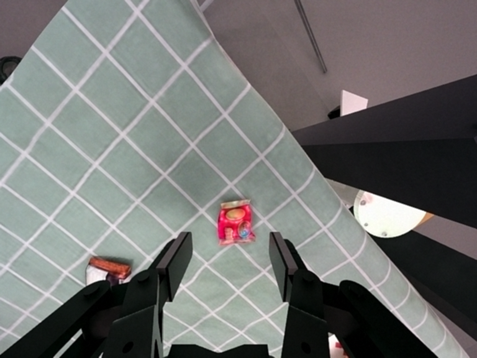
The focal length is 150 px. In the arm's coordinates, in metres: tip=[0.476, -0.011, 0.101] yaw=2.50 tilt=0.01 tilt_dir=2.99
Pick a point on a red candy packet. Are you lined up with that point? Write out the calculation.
Red candy packet: at (240, 216)
Spot straight below the gripper: (231, 226)
Error right in the image ≈ 0.009 m
Error up in the image ≈ 0.010 m
Image right, in the arm's axes = (cos(yaw), sin(yaw)) = (cos(2.50), sin(2.50)) = (-0.801, 0.598)
Image up, in the arm's axes = (-sin(yaw), cos(yaw)) = (-0.598, -0.801)
Move = error right × image right + error up × image up = 0.009 × (-0.801, 0.598) + 0.010 × (-0.598, -0.801) = (-0.013, -0.003) m
Goal = tip + move = (0.476, -0.011) + (-0.013, -0.003) = (0.463, -0.014) m
Length of the move = √((-0.013)² + (-0.003)²) = 0.013 m
Lined up (within 0.02 m)? 0.013 < 0.02, so yes
